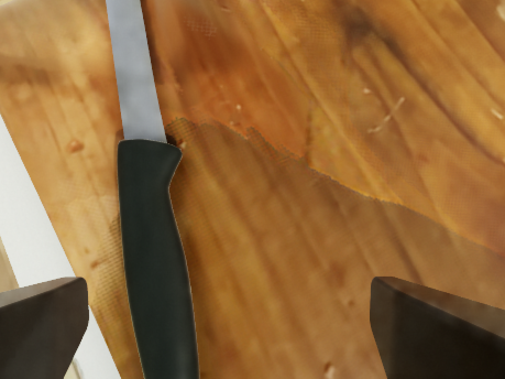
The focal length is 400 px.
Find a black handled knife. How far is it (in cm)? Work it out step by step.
Pixel: (145, 240)
Opposite edges: (117, 183), (171, 179)
Span in the image = sqrt((171 - 117)^2 + (183 - 179)^2) = 54 px
Physical span: about 2.6 cm
Distance = focal length * physical span / span in the image = 400 * 2.6 / 54 = 19.3 cm
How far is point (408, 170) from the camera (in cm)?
21.1
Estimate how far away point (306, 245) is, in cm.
20.2
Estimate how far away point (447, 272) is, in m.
0.199
